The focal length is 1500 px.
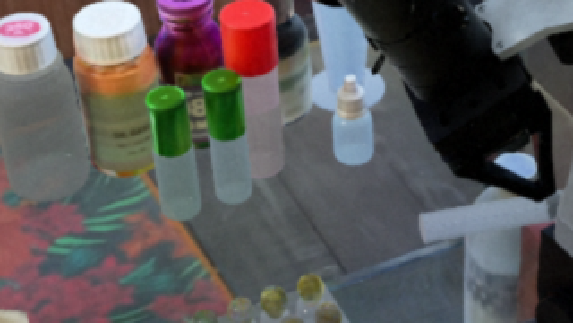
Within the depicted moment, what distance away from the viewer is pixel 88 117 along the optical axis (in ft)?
3.317

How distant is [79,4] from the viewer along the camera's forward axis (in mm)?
2590

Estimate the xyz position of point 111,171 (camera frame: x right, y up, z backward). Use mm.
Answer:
(-119, -7, -1032)

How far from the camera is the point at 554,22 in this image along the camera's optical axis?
841 millimetres

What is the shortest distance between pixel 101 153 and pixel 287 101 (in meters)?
0.135

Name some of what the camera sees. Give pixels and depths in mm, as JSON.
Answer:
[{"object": "translucent bottle", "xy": [43, 122], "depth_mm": 979}]

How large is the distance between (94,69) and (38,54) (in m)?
0.044

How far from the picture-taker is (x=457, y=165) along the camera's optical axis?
0.863 metres

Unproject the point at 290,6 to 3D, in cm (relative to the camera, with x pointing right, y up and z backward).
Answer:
(0.3, 10.6, -102.8)

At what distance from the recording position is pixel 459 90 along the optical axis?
856mm

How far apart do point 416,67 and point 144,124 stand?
239 millimetres

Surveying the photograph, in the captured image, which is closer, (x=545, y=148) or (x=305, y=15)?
(x=545, y=148)

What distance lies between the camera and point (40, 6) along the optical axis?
2561 millimetres

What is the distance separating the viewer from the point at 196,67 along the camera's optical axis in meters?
1.012

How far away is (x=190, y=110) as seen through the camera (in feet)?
3.385

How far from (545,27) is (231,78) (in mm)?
216

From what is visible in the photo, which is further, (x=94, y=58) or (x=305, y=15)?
(x=305, y=15)
